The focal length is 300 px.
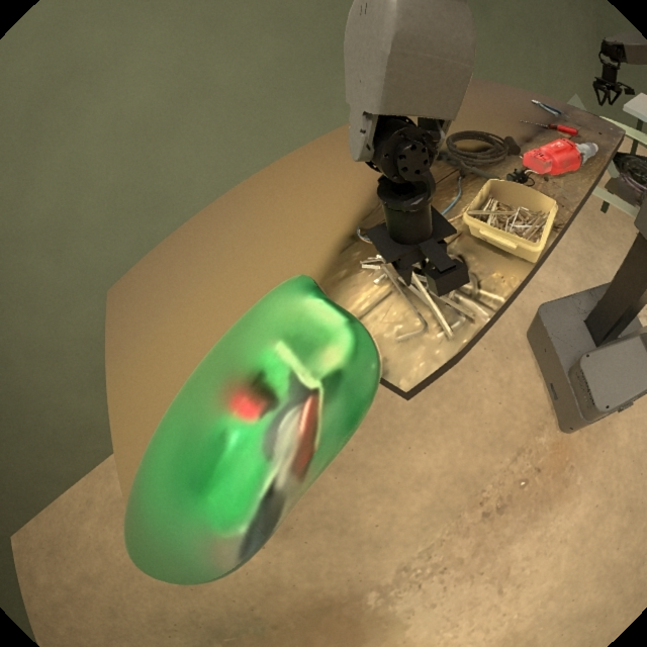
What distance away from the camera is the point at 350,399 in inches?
13.97

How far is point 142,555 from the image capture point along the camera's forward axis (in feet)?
0.992

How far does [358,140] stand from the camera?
9.27 inches

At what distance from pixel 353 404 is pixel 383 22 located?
38.8cm

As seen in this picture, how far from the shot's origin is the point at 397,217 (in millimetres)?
310

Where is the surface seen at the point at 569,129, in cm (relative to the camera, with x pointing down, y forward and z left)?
(-60.0, 54.9, -76.3)

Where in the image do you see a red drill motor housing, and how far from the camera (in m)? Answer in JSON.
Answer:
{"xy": [560, 161], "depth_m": 0.451}

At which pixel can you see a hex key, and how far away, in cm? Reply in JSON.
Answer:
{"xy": [433, 305], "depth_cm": 41.9}

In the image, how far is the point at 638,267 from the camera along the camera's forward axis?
485 millimetres

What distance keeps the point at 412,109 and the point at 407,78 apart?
0.104ft

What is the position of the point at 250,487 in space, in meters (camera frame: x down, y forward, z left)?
(0.195, 0.308, 0.087)

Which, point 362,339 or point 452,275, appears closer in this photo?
point 452,275

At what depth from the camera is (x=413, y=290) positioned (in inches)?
17.90

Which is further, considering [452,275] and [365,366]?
[365,366]

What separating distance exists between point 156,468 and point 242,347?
224mm

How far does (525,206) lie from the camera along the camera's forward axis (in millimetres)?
461

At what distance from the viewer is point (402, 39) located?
139mm

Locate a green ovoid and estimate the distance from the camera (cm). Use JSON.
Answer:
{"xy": [215, 490], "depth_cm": 30.5}

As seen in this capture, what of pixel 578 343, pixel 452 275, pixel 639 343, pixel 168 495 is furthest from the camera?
pixel 578 343

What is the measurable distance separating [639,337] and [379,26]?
104.1cm
